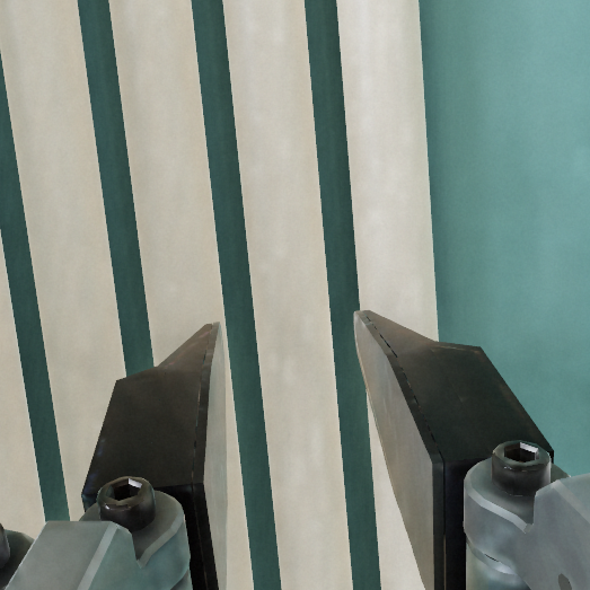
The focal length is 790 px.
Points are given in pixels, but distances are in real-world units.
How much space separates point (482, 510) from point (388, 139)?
9.5 cm

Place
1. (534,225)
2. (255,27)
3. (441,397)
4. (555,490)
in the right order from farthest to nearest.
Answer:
(534,225), (255,27), (441,397), (555,490)

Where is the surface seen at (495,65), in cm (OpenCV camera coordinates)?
(4.2, -4.8, 17.0)

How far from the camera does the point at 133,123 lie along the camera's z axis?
0.500ft

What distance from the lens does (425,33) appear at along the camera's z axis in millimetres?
168

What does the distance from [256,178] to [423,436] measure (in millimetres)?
82

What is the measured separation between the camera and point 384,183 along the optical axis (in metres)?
0.154

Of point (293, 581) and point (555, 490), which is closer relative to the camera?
point (555, 490)

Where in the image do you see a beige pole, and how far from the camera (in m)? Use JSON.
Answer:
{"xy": [385, 172], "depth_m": 0.154}

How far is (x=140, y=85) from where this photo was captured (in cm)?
15.0

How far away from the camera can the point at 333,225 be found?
17.3cm

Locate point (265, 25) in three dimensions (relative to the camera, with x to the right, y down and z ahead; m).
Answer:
(-0.006, -0.050, 0.149)

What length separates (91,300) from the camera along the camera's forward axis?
156mm

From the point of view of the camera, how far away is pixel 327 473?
0.537ft

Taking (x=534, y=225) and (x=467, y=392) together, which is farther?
(x=534, y=225)

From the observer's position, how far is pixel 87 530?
2.34 inches

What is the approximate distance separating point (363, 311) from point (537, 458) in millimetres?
64

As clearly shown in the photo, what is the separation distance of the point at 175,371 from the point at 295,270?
0.056 meters
